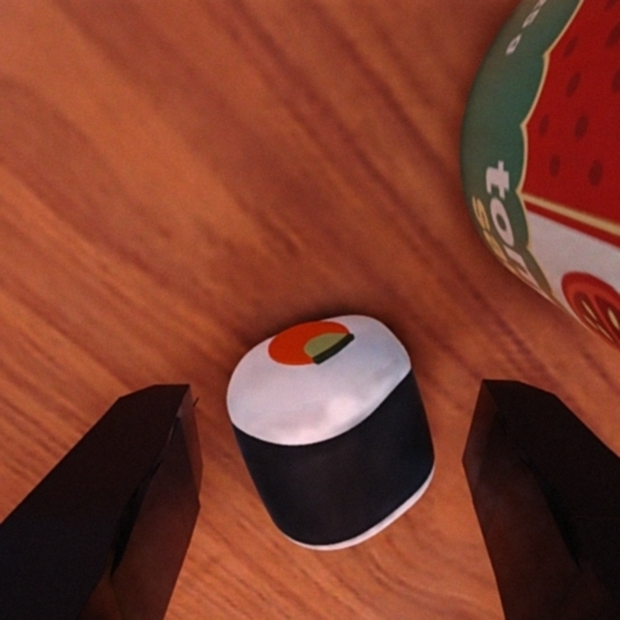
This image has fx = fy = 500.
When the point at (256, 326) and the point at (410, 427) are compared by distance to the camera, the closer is the point at (410, 427).
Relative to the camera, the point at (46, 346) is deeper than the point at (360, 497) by 2.6 cm.
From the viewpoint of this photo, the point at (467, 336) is 10.6 cm away.
